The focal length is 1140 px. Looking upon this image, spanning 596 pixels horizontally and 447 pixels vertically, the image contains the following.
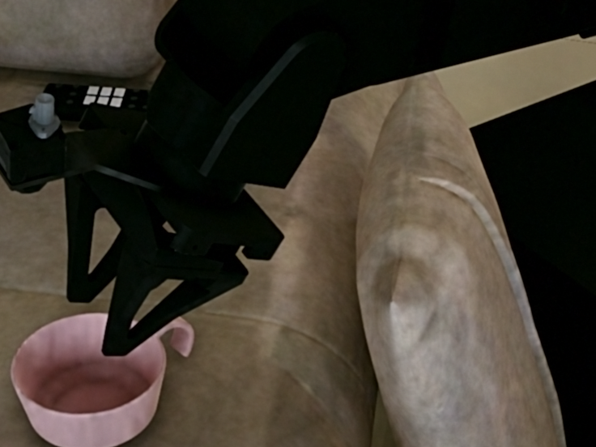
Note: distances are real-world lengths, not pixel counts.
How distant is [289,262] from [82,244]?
23.0 centimetres

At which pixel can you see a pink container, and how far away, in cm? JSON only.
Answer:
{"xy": [101, 393], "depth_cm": 66.0}

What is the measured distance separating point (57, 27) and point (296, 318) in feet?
1.13

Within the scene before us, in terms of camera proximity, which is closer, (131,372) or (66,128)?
(131,372)

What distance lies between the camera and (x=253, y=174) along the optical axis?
1.702 ft

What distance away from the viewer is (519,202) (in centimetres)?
109.9

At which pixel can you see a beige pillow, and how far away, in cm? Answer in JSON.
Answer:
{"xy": [454, 305], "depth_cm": 66.2}

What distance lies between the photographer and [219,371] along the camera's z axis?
687 millimetres

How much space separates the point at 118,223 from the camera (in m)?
0.53

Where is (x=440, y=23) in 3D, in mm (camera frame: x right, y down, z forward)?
(68, -96, 547)

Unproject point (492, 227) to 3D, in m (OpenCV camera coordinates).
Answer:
(0.124, 0.002, 0.725)

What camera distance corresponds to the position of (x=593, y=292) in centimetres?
99.8

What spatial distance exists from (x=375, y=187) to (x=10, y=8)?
37.2cm

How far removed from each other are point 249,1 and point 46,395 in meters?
0.28

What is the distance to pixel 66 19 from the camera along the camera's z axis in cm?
91.5

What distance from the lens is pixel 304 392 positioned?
2.270ft

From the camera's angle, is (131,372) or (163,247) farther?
(131,372)

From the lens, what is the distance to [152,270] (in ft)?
1.69
